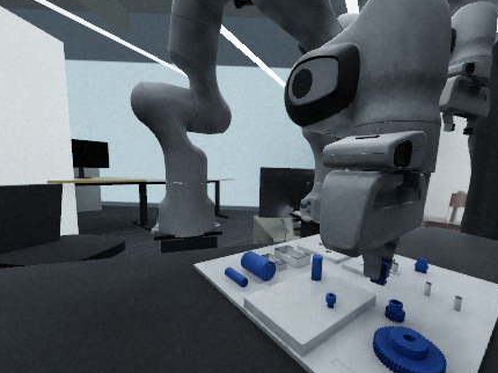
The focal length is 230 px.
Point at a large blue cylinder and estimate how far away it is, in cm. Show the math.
Pixel: (256, 262)
Opposite edges: (243, 255), (274, 275)
Size in the image = √((274 − 243)² + (275 − 255)²) = 37 px
Actual size ≈ 6.3 cm
Depth = focal length × actual size / size in the image = 230 × 6.3 / 37 = 39.2 cm
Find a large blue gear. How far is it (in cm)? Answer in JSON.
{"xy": [395, 346], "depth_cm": 22.3}
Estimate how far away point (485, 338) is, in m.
0.26
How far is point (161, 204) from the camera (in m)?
0.61
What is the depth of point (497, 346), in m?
0.26
